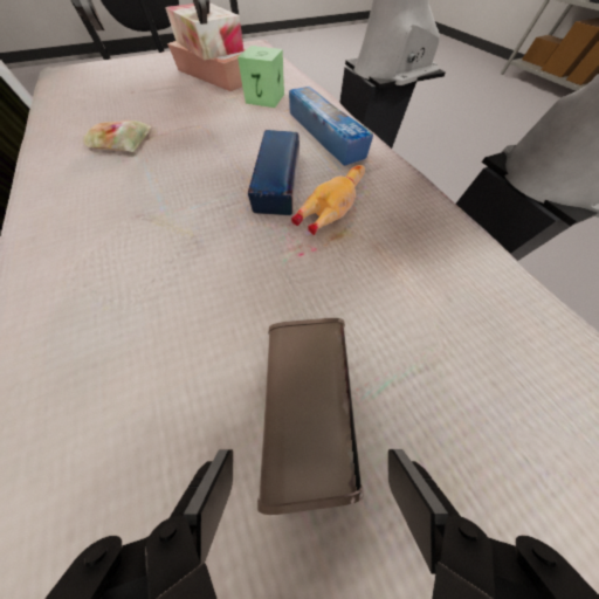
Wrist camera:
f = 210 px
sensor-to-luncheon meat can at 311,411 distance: 0.108 m
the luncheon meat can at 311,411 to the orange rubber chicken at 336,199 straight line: 0.243 m
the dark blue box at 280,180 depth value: 0.279 m
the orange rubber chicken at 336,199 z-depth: 0.261 m
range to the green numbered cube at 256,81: 0.419 m
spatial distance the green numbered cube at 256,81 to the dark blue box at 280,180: 0.321 m
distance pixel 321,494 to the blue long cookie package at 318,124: 0.478 m
